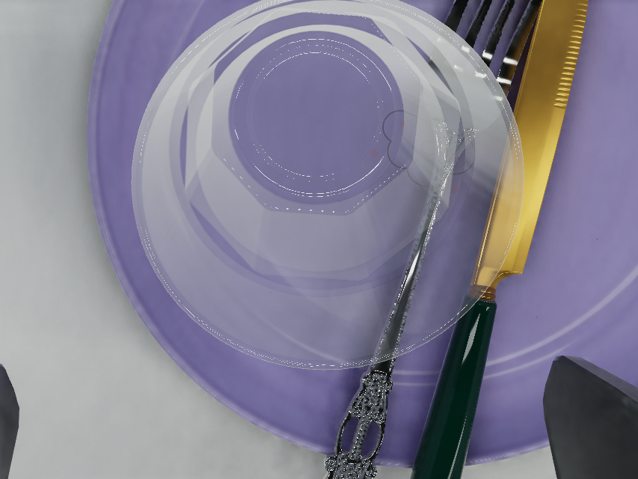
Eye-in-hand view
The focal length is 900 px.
<question>In this picture, how far from the camera is the silver fork seen at column 339, row 466, in inches?</question>
<answer>It's 11.1 inches away.</answer>
<question>Where along the depth axis is the clear glass seen at column 284, row 111, counting from the camera, in inches?</question>
<answer>About 10.6 inches from the camera.</answer>
<question>How far is point column 63, row 196 from where the picture was taken, in inches?</question>
<answer>I'd say 11.2 inches.</answer>
<question>Give me the depth of point column 608, row 334. Give it in inches.</question>
<answer>Close to 11.6 inches.</answer>
<question>Work out how far point column 595, row 197 is from the camera's viewpoint. Give it in inches.</question>
<answer>Estimated at 11.3 inches.</answer>
<question>distance the silver fork seen at column 339, row 466 and the clear glass seen at column 284, row 111
Give it in inches.</question>
<answer>4.4 inches or so.</answer>
<question>Let me check the distance from point column 595, row 197 to point column 608, row 334. Give it in inches.</question>
<answer>I'd say 1.8 inches.</answer>
